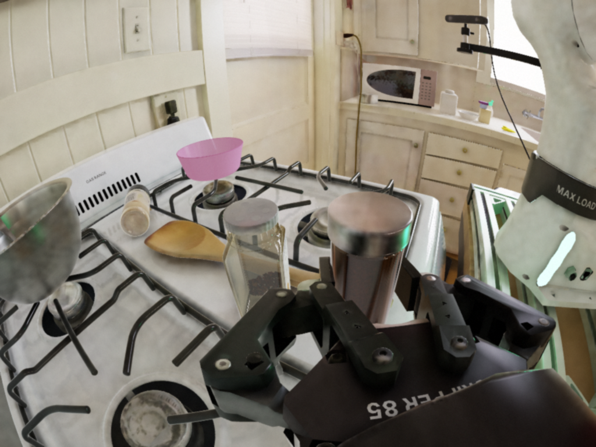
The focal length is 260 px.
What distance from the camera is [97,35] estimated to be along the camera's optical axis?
0.33 m

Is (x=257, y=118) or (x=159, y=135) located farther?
(x=257, y=118)

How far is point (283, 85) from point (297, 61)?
192 millimetres

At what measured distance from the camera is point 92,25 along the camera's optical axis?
30.6cm

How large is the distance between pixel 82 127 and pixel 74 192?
0.16 m

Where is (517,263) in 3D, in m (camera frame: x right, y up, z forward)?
(0.271, -0.049, 0.241)

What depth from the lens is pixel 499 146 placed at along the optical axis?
3.651 feet

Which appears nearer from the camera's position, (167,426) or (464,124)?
(167,426)

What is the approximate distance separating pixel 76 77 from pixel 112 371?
0.52m

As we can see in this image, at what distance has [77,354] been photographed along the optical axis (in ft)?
0.63

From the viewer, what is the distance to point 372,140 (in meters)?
1.49

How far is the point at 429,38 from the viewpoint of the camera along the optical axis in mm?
1187

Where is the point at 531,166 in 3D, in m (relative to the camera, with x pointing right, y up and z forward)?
(0.280, 0.069, 0.219)

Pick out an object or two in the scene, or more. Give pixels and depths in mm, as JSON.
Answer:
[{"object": "square glass jar", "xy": [253, 275], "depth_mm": 174}, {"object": "stove grate", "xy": [182, 357], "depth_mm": 162}, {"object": "drawer", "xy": [481, 155], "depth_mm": 1192}, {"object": "pink bowl", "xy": [204, 160], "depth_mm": 378}, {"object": "spice container", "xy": [136, 203], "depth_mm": 332}]

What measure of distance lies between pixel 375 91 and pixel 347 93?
0.18 meters

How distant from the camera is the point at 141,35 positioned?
41.4 centimetres

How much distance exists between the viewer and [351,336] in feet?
0.26

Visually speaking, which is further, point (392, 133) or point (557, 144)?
point (392, 133)
